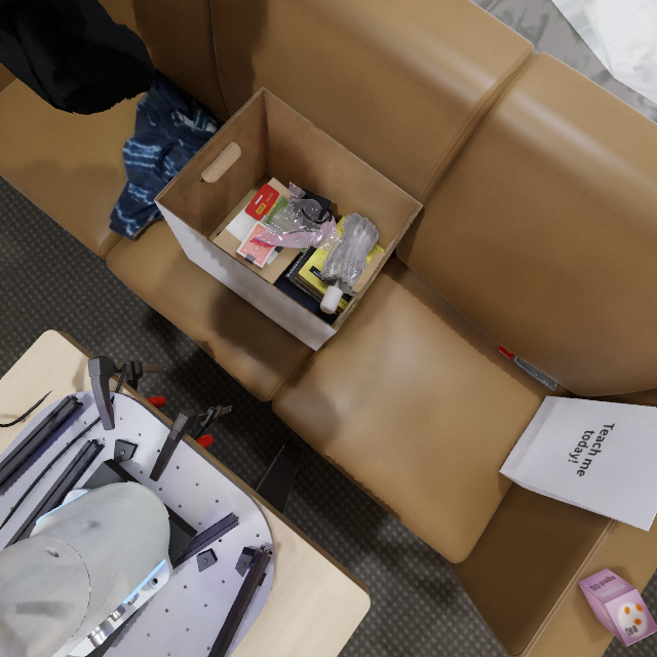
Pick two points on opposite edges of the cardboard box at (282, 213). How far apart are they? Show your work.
Real size ≈ 40.2 cm
Opposite edges: (198, 151), (372, 281)
Apparent size = √((372 - 198)² + (281 - 151)²) = 217 px
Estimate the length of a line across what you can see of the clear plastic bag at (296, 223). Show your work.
Real size ≈ 14.7 cm
Opposite edges: (275, 214), (335, 242)
Apparent size = √((335 - 275)² + (242 - 214)²) = 66 px
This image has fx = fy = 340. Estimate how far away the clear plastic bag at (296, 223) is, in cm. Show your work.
Distance = focal length × real size / apparent size = 340 × 14.7 / 66 = 75.7 cm
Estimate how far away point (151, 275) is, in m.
0.870
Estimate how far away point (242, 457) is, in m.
1.241
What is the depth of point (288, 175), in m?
0.847
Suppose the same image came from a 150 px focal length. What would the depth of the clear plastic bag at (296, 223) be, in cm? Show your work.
Distance = focal length × real size / apparent size = 150 × 14.7 / 66 = 33.4 cm
